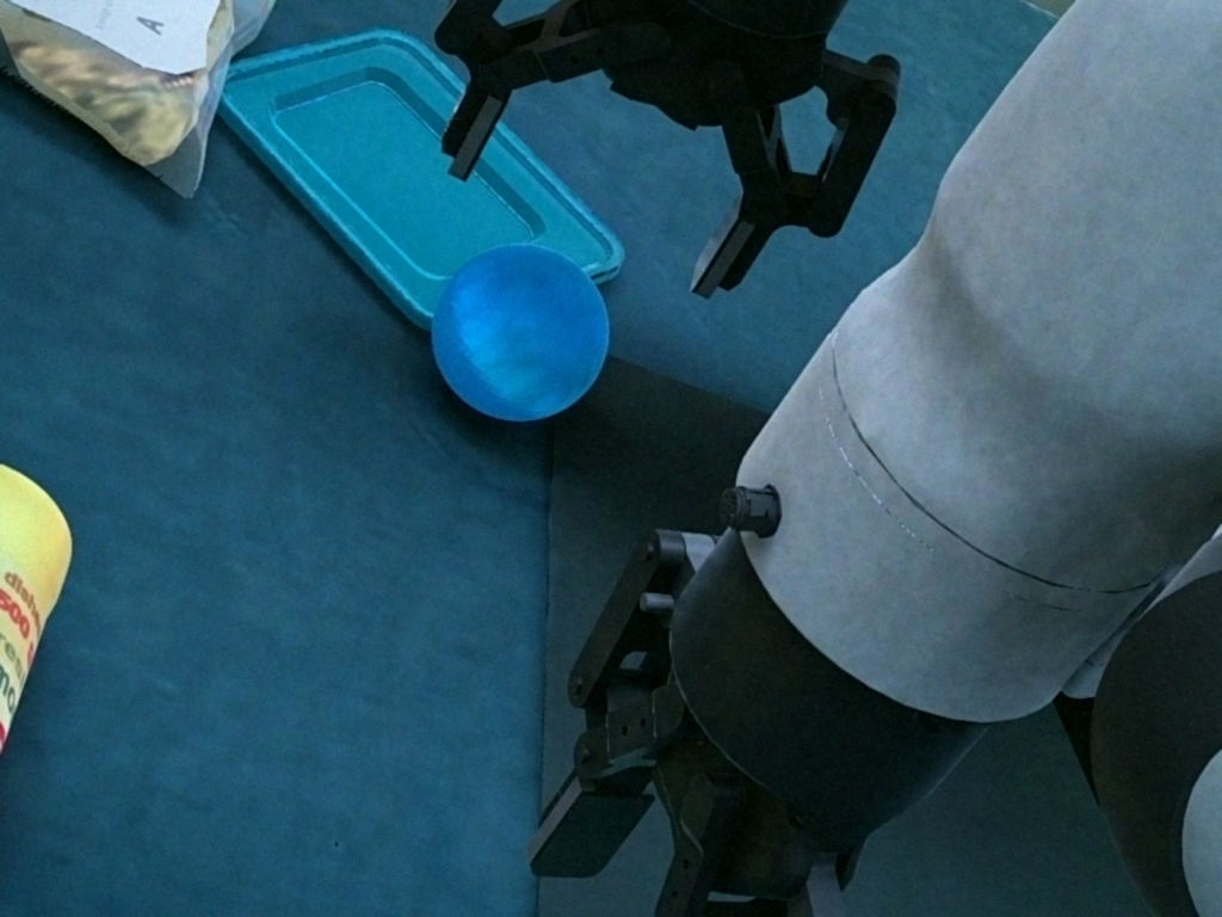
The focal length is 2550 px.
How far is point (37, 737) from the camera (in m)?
0.735
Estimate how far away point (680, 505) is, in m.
0.928
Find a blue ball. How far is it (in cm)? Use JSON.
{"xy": [525, 364], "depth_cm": 87.8}
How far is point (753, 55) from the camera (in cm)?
81.1
